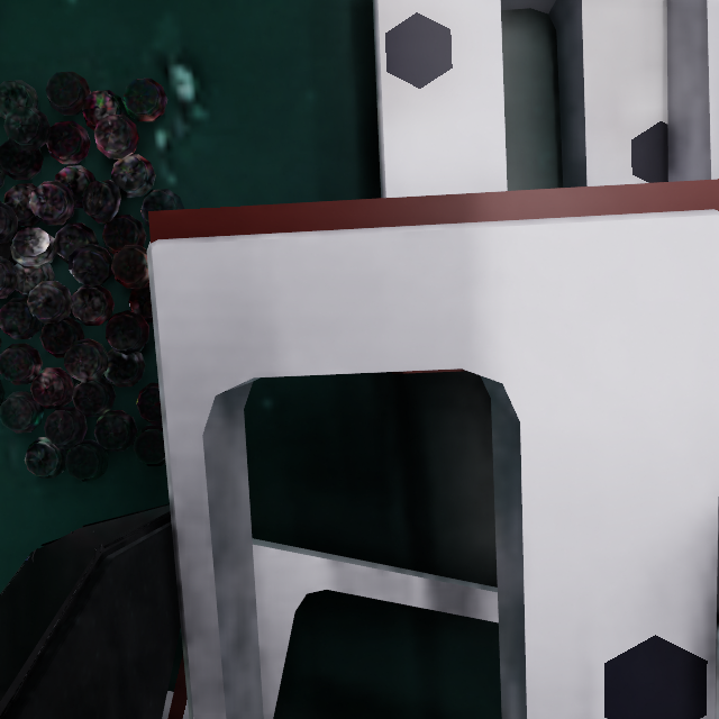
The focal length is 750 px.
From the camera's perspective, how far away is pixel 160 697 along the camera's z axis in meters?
0.086

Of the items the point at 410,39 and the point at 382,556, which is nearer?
the point at 410,39

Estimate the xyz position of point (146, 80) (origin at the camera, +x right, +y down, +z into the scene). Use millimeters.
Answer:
(-50, -65, 175)

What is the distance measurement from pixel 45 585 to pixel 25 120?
13.7 centimetres

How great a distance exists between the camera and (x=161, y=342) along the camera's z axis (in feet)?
0.287

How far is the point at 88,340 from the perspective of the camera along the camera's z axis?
0.580ft

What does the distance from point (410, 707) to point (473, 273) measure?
13.7 centimetres

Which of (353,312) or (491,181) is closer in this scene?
(353,312)

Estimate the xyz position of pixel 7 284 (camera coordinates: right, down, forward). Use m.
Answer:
(-0.083, -0.018, 0.176)

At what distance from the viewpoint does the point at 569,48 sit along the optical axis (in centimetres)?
16.5

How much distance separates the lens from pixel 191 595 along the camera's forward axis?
9.2 centimetres

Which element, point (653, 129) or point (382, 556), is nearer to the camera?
point (653, 129)

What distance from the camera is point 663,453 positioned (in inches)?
3.41

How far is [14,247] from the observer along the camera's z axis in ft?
0.571

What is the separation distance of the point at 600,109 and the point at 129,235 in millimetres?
109

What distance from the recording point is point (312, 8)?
0.176m

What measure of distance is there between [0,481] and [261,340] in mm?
129
